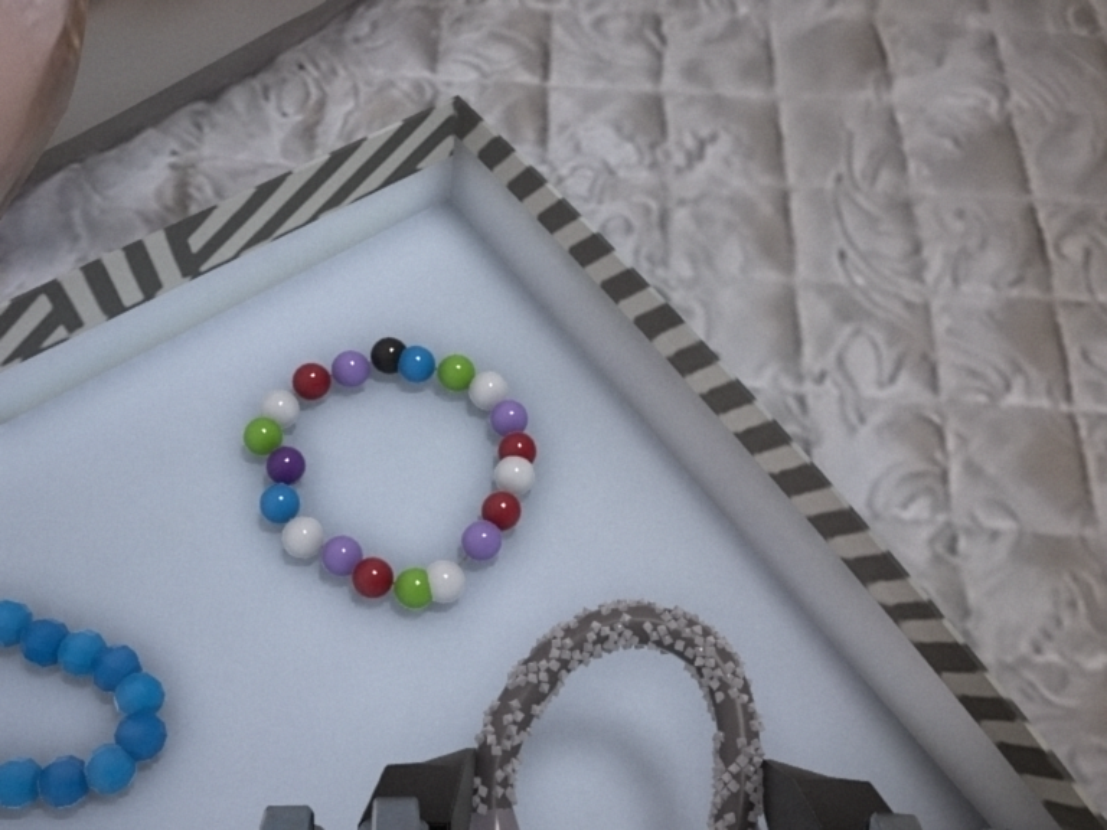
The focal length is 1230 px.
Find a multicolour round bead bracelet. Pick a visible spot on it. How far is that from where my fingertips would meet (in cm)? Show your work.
Where the fingertips would meet: pixel (616, 765), depth ≈ 23.0 cm
Multicolour round bead bracelet: pixel (414, 362), depth ≈ 30.6 cm
Ahead = object depth - fingertip depth = 30.6 - 23.0 = 7.6 cm
Right of the fingertips ≈ -4.7 cm
Down from the fingertips ≈ -7.9 cm
Distance = √(ahead² + right² + down²) = √(7.6² + (-4.7)² + (-7.9)²) = 11.9 cm
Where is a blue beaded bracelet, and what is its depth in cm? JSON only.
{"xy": [87, 652], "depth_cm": 26.7}
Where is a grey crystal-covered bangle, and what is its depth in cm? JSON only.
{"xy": [685, 636], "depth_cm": 23.1}
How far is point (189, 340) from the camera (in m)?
0.32
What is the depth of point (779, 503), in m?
0.28
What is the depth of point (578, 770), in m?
0.27
